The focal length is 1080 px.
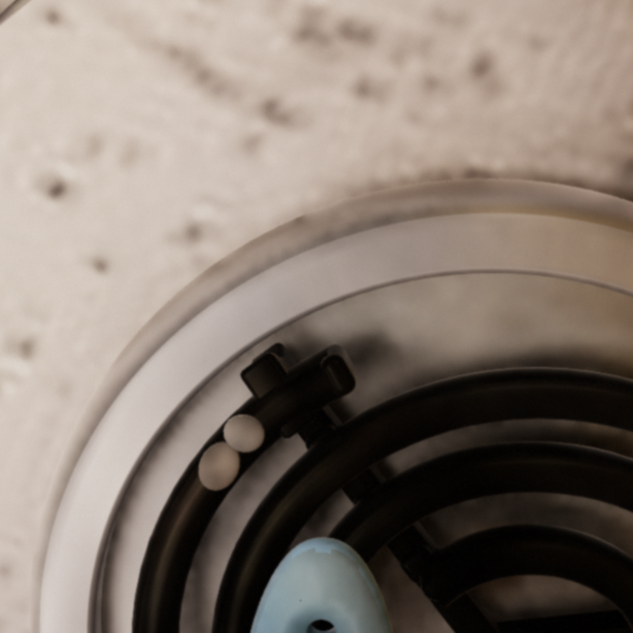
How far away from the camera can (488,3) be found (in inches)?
5.92

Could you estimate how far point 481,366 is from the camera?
154 millimetres

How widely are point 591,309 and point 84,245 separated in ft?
0.241

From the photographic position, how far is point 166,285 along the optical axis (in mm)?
160

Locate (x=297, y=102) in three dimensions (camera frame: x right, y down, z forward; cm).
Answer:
(-0.3, -3.0, 15.4)

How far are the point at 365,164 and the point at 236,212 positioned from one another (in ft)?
0.065

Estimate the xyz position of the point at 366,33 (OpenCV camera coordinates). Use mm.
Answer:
(7, -39, 152)

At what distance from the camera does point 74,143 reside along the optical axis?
15.6 cm

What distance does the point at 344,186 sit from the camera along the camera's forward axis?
0.512 ft

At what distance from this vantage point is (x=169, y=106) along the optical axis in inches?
6.09

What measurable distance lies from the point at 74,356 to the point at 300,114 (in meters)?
0.049

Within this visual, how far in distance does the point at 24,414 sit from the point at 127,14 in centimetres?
6.0

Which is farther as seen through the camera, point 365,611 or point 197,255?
point 197,255

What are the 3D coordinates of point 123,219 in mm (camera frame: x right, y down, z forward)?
(-28, -14, 158)

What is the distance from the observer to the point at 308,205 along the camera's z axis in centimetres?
15.7

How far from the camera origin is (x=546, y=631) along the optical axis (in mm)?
157

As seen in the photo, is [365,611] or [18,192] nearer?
[365,611]

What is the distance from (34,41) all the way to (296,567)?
84 mm

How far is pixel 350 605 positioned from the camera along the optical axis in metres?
0.115

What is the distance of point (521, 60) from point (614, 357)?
0.044 metres
